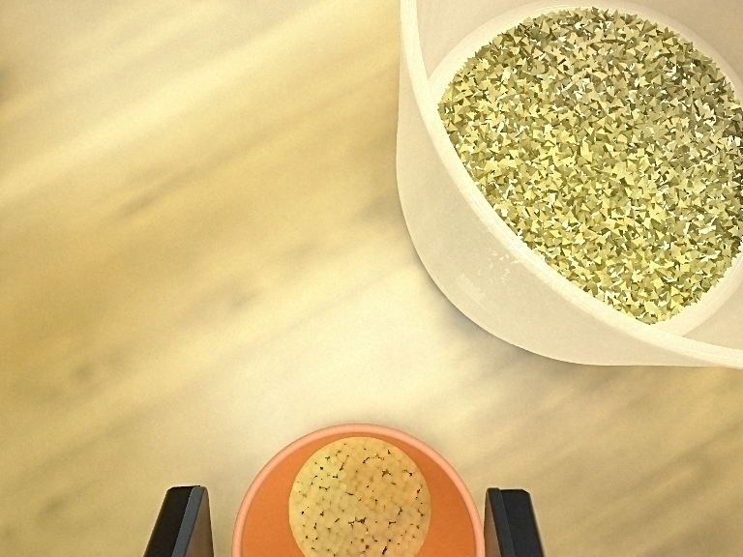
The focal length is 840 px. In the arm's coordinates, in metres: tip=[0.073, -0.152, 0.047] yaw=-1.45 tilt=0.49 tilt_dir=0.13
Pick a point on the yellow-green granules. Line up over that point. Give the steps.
Yellow-green granules: pixel (602, 272)
Going straight down, the gripper lands at: (354, 499)
Gap right in the picture ≈ 0.052 m
Gap up in the picture ≈ 0.048 m
Picture right, in the arm's axes = (cos(yaw), sin(yaw)) = (cos(-1.45), sin(-1.45)) = (0.121, -0.993)
Picture up, in the arm's axes = (-sin(yaw), cos(yaw)) = (0.993, 0.121)
Move = gap right × picture right + gap up × picture up = 0.052 × (0.121, -0.993) + 0.048 × (0.993, 0.121) = (0.054, -0.046) m
New position = tip + move = (0.073, -0.152) + (0.054, -0.046) = (0.127, -0.198) m
Length of the move = √(0.054² + (-0.046)²) = 0.071 m
Already lined up (within 0.02 m)? 0.071 ≥ 0.02, so no
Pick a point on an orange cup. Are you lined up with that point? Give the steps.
Orange cup: pixel (450, 516)
Going straight down, the gripper lands at: (354, 499)
Gap right in the picture ≈ 0.018 m
Gap up in the picture ≈ 0.000 m
Picture right, in the arm's axes = (cos(yaw), sin(yaw)) = (cos(-1.45), sin(-1.45)) = (0.121, -0.993)
Picture up, in the arm's axes = (-sin(yaw), cos(yaw)) = (0.993, 0.121)
Move = gap right × picture right + gap up × picture up = 0.018 × (0.121, -0.993) + 0.000 × (0.993, 0.121) = (0.002, -0.018) m
New position = tip + move = (0.073, -0.152) + (0.002, -0.018) = (0.075, -0.170) m
Length of the move = √(0.002² + (-0.018)²) = 0.018 m
Lined up (within 0.02 m)? 0.018 < 0.02, so yes
